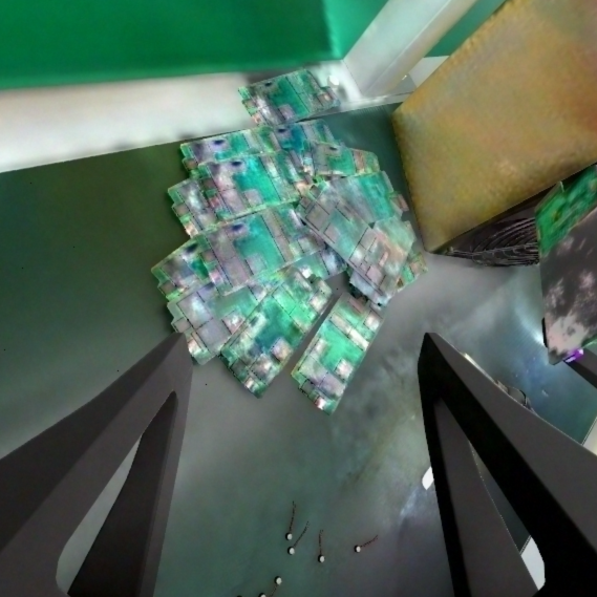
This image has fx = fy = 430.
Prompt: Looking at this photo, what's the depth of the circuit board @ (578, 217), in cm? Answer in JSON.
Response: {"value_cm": 18.0}

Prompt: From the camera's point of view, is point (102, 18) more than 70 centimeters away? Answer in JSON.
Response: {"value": false}

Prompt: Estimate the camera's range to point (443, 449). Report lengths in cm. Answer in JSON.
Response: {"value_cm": 9.9}

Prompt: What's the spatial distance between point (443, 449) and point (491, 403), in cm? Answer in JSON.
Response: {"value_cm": 2.7}

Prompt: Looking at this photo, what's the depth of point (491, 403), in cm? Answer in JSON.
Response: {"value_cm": 7.7}

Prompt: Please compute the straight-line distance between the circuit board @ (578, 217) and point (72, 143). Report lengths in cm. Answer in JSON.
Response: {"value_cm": 26.2}

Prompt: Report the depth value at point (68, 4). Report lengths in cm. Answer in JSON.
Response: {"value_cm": 28.3}

